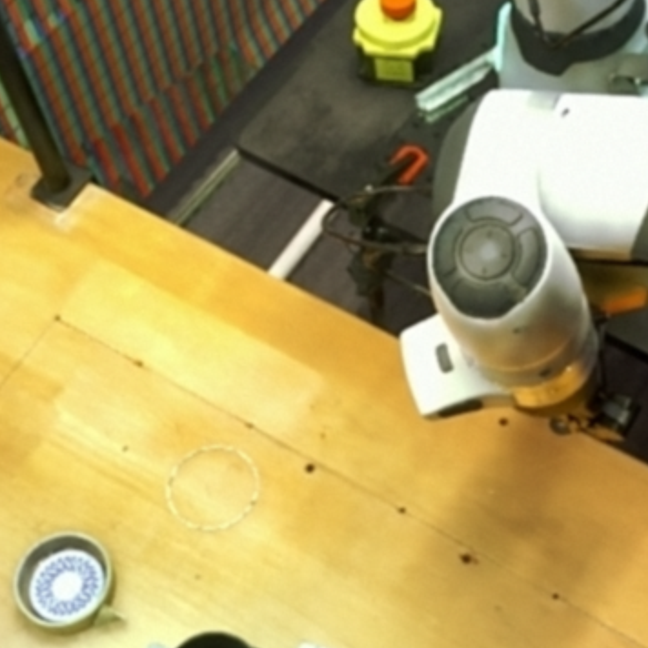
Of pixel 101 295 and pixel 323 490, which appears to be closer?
pixel 323 490

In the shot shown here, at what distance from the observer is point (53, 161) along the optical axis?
1409mm

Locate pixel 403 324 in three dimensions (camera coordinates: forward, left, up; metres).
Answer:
(2.346, -0.129, -0.001)

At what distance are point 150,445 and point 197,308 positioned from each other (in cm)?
14.7

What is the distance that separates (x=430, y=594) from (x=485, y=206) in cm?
45.6

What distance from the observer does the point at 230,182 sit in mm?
2550

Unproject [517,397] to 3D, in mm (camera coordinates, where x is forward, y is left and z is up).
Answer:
(948, -127, -48)

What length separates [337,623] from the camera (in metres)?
1.176

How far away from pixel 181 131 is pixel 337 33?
860 millimetres

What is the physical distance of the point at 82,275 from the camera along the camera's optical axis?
1397 mm

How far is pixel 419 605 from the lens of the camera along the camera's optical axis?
3.859ft

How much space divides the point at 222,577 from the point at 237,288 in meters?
0.292

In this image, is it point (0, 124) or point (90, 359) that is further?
point (0, 124)

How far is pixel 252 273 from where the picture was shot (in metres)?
1.375

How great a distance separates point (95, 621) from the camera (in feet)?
3.883

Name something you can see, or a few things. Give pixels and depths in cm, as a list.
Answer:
- yellow stop box (414, 30): 145.2 cm
- tape roll (82, 623): 118.6 cm

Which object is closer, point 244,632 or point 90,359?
point 244,632

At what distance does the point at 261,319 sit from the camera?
1.345 metres
